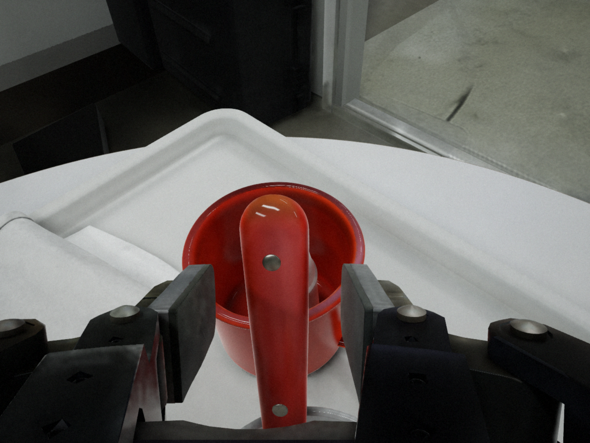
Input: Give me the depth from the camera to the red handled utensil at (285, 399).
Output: approx. 5.0 in
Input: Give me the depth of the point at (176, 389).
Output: approx. 3.5 in
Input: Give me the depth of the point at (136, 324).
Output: approx. 2.9 in
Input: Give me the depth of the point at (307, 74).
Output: approx. 63.0 in
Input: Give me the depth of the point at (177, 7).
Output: approx. 58.8 in
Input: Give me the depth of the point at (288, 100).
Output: approx. 63.6 in
